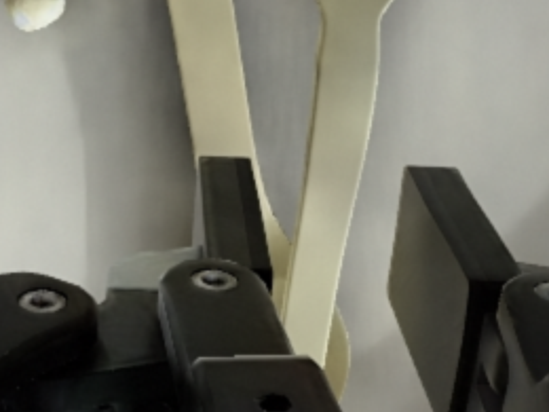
the popcorn crumb at [32, 11] camera depth - 0.205 metres.
the spot at [129, 5] distance from lens - 0.216 metres.
the spot at [188, 301] depth value - 0.122 metres.
farther from viewpoint the spot at [233, 320] vs the spot at [79, 197] - The spot at [79, 197].
further back: the spot at [518, 336] or the spot at [402, 286] - The spot at [402, 286].
camera range to the spot at [243, 315] - 0.121 metres.
distance the popcorn crumb at [32, 11] to the spot at [129, 5] - 0.020 metres.
